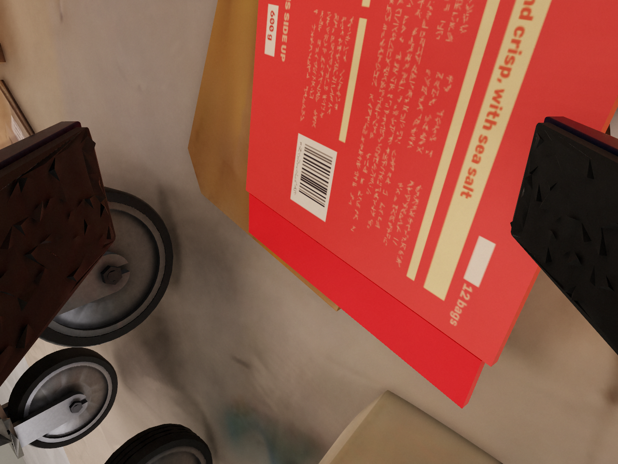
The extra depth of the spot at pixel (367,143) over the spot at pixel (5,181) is 7.2 in.
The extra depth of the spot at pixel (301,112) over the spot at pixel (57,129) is 7.9 in.
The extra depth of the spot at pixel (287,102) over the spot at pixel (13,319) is 8.9 in.
